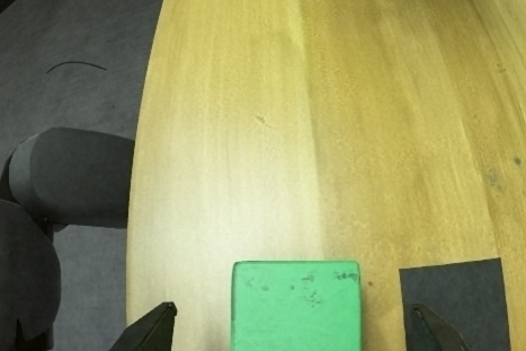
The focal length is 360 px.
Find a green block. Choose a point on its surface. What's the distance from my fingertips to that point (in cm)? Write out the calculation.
Where the fingertips would meet: at (291, 310), depth ≈ 10.7 cm
Green block: at (288, 300), depth ≈ 10.5 cm
Ahead = object depth - fingertip depth = 10.5 - 10.7 = -0.2 cm
Right of the fingertips ≈ -0.1 cm
Down from the fingertips ≈ -0.4 cm
Total distance = √(ahead² + right² + down²) = √((-0.2)² + (-0.1)² + (-0.4)²) = 0.5 cm
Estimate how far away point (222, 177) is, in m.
0.160
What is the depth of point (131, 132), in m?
1.060
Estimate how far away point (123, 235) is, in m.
0.963
